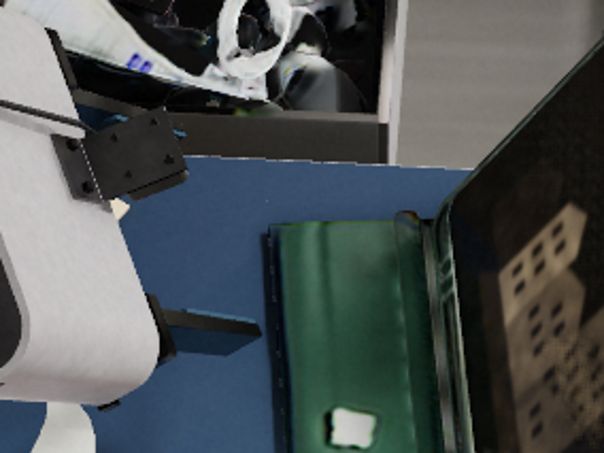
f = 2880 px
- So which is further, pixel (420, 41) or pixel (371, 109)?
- It would be pixel (420, 41).
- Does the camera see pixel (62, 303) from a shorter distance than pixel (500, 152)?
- yes
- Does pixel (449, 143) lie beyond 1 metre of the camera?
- yes
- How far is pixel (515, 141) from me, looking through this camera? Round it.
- 1.2 metres or so.
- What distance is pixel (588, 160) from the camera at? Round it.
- Roughly 1.2 metres.
